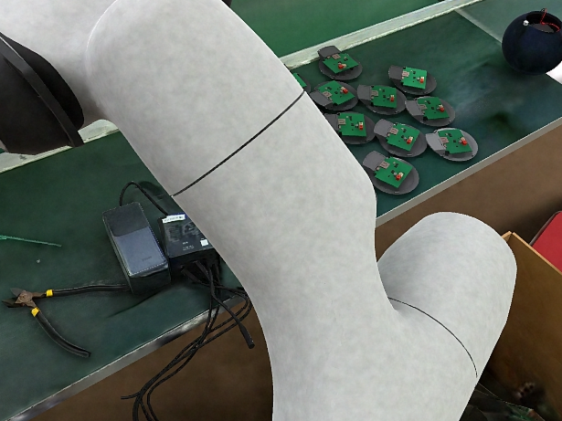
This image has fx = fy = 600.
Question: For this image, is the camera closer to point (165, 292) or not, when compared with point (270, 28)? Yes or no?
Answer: yes

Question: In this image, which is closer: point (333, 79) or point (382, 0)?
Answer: point (333, 79)

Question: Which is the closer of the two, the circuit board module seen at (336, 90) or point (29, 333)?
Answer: point (29, 333)

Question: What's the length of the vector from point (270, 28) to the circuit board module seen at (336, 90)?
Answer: 0.26 m

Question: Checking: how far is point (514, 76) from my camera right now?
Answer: 1.23 m

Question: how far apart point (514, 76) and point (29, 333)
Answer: 1.02 m

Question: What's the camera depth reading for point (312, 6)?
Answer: 1.37 m

